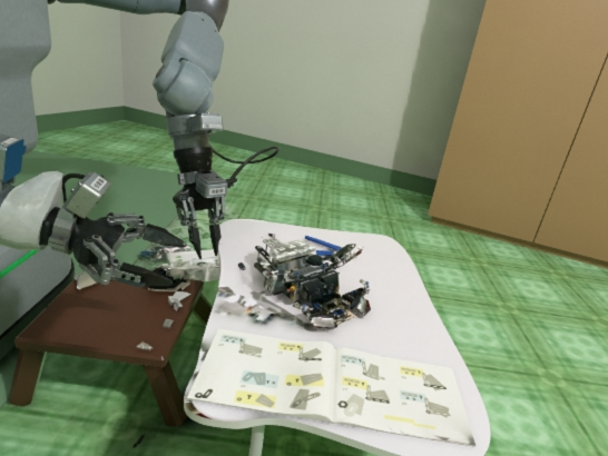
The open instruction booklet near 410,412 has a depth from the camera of 0.55 m.
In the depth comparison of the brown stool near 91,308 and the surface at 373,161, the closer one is the brown stool near 91,308.
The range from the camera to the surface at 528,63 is 1.60 m.
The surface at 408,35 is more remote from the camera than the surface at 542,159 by 0.45 m.
